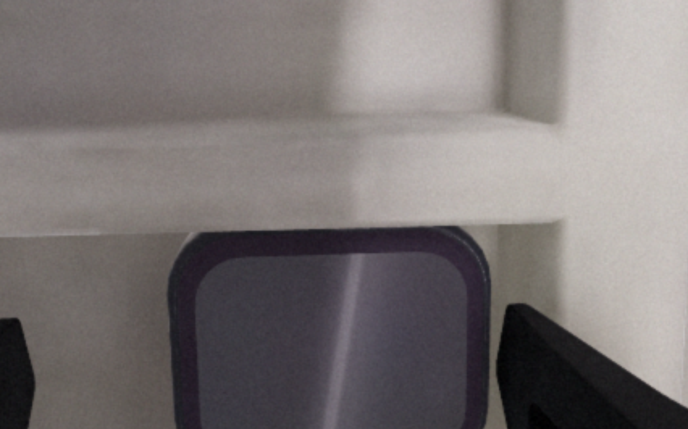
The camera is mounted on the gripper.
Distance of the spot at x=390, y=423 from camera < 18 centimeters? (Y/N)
Y
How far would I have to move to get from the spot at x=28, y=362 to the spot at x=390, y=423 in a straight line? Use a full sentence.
The segment joining the spot at x=28, y=362 and the spot at x=390, y=423 has a length of 5.6 centimeters.
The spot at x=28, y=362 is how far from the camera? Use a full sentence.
From the lens, the spot at x=28, y=362 is about 11.3 centimeters away.
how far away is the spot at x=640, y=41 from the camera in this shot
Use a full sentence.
In camera coordinates, the spot at x=640, y=41 has a depth of 10.5 centimeters.
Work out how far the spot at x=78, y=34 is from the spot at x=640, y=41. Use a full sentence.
A straight line from the spot at x=78, y=34 to the spot at x=640, y=41 would be 8.4 centimeters long.
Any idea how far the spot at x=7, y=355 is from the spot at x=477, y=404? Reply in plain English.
Straight-line distance, the spot at x=7, y=355 to the spot at x=477, y=404: 7.0 centimeters.
